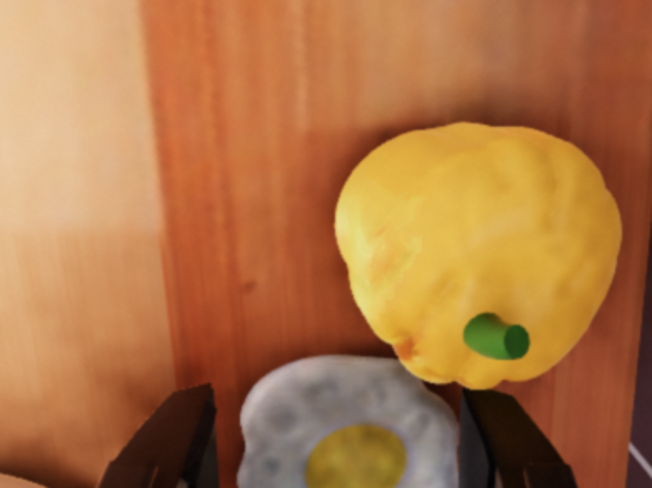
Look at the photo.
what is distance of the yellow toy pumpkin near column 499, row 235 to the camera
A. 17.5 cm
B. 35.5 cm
A
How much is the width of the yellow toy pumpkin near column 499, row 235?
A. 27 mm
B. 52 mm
B
